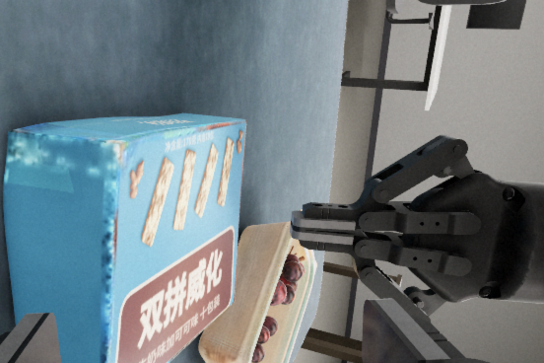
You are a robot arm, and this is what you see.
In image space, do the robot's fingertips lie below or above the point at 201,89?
Below
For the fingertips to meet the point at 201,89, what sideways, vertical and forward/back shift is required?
Left 0.1 inches, then up 2.8 inches, then forward 10.5 inches
